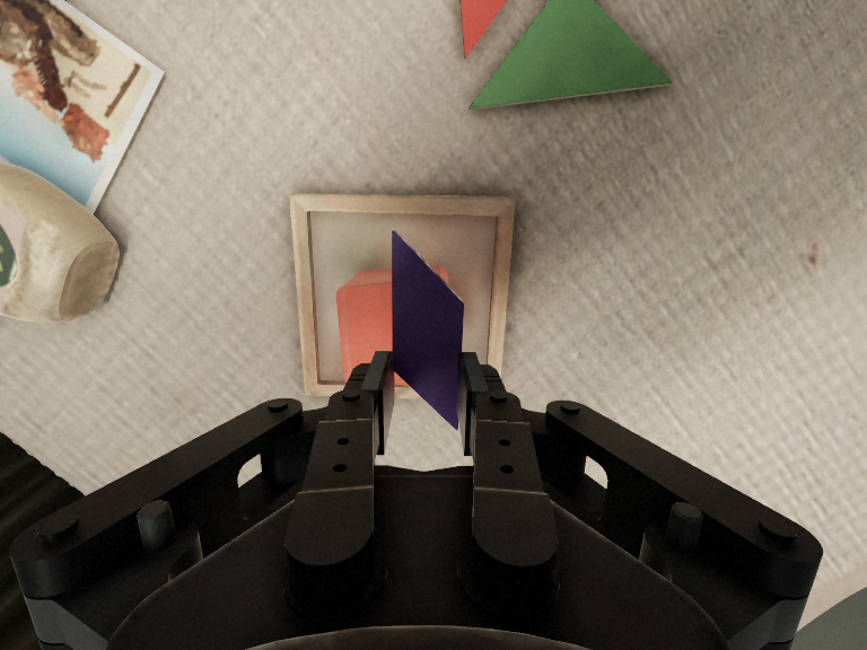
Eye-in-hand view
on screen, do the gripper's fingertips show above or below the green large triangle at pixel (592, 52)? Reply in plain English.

In the image, the gripper's fingertips are below the green large triangle at pixel (592, 52).

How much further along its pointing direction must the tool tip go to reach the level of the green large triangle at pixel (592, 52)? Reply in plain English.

The approach depth from the fingertips to the green large triangle at pixel (592, 52) is about 9.2 cm.

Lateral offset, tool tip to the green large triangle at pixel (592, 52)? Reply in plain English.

In the left-right direction, the green large triangle at pixel (592, 52) is displaced from the claw by 8.2 cm to the right.

